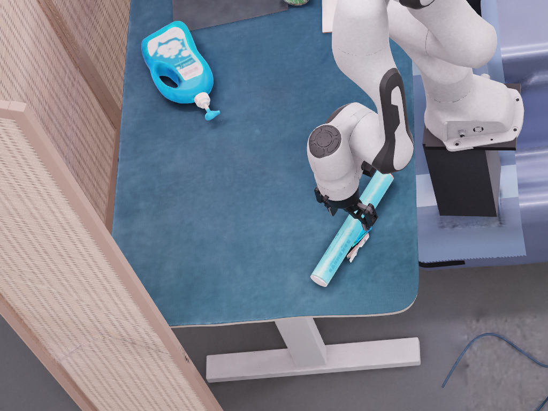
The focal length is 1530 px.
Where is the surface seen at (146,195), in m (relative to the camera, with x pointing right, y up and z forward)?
(-0.297, 0.023, 3.562)

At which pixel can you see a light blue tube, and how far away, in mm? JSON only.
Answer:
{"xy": [325, 265], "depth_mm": 3324}

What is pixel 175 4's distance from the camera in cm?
382.1

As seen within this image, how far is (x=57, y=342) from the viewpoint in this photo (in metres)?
3.552

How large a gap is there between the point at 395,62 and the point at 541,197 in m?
0.502

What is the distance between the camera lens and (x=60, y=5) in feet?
13.336

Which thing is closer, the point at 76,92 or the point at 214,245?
the point at 214,245

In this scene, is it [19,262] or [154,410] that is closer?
[19,262]

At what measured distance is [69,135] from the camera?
409.4 centimetres

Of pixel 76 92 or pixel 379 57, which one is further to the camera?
pixel 76 92

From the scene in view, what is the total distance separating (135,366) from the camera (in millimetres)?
3546

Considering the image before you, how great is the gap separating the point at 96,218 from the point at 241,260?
650 millimetres

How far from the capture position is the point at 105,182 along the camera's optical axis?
4.359 meters

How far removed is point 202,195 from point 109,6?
1.040 meters

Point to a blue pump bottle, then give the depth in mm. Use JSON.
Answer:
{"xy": [176, 62], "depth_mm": 3657}

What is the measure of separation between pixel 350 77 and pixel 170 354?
30.80 inches

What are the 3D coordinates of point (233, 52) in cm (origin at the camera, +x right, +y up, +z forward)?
(-9.9, 37.1, 371.2)

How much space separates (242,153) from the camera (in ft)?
11.690

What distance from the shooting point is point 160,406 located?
3.766 metres
